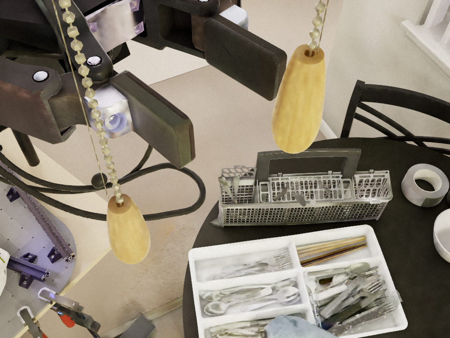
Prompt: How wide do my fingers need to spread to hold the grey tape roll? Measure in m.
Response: 0.12 m

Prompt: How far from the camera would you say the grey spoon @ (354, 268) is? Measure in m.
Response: 1.34 m

